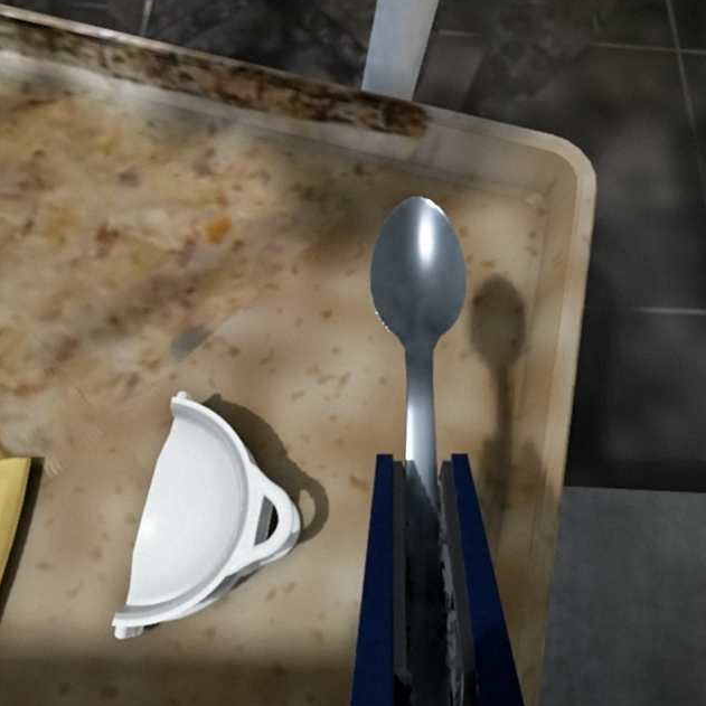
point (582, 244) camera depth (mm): 273
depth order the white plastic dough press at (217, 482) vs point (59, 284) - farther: point (59, 284)
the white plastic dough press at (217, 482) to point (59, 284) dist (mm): 119
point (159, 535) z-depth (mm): 233
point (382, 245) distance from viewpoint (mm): 173
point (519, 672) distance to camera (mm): 221
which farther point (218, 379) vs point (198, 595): point (218, 379)
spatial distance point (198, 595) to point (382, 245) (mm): 132
